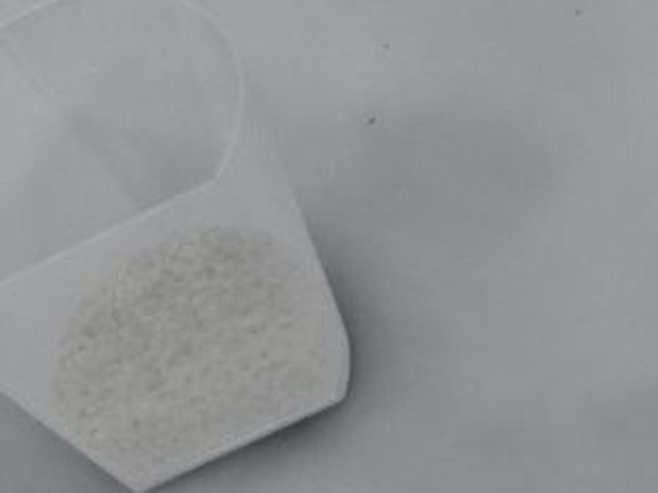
| more remote of the translucent plastic measuring cup at (193, 297) and the point at (527, 20) | point at (527, 20) |
| depth at the point at (455, 331) (millimetres) | 235 |
| the point at (284, 102) distance from lens (millimetres) | 288 |
| the point at (527, 20) distance from the translucent plastic measuring cup at (193, 297) (millimetres) | 133 |
| range offset the point at (424, 106) behind the point at (396, 345) (millimetres) | 36 |
